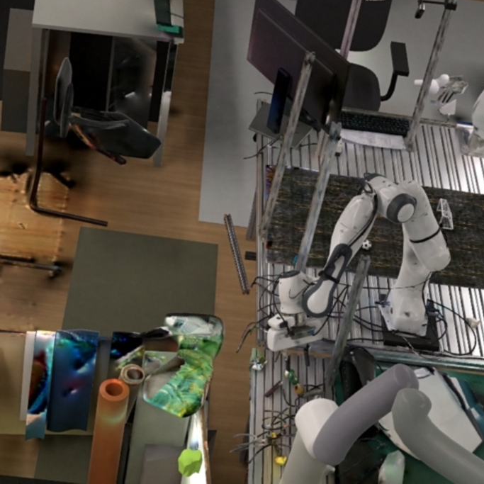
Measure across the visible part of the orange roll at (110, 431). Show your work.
Physical size ≈ 10.2 cm
Opposite edges: (94, 430), (123, 433)
Size in the image = √((123 - 94)² + (433 - 430)²) = 29 px
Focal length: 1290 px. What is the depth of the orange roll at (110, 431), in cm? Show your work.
Depth = focal length · physical size / size in the image = 1290 · 10.2 / 29 = 453.7 cm
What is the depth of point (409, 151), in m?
5.543
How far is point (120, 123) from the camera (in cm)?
564.7
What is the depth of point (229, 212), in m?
6.187
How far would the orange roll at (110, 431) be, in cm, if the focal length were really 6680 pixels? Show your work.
Depth = focal length · physical size / size in the image = 6680 · 10.2 / 29 = 2349.5 cm
